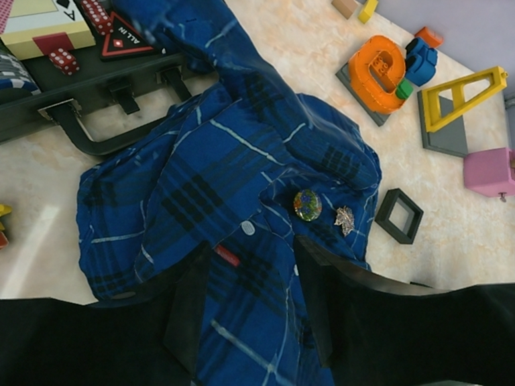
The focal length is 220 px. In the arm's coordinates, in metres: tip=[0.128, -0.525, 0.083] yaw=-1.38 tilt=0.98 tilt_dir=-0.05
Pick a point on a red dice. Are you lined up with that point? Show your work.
Red dice: at (96, 20)
Spot straight below the gripper: (228, 234)
Offset right in the picture: about -0.121 m
Offset up in the picture: about 0.211 m
Picture right, in the arm's axes = (cos(yaw), sin(yaw)) = (cos(-1.38), sin(-1.38)) = (0.190, -0.982)
Picture up, in the arm's axes = (-sin(yaw), cos(yaw)) = (0.982, 0.190)
Move = offset right * picture right + offset up * picture up = -0.121 * (0.190, -0.982) + 0.211 * (0.982, 0.190) = (0.184, 0.159) m
Target = tip + move = (0.128, -0.525) + (0.184, 0.159) = (0.312, -0.366) m
Distance to move = sqrt(0.184^2 + 0.159^2) = 0.243 m
Lined up (within 0.02 m)? 0.243 >= 0.02, so no
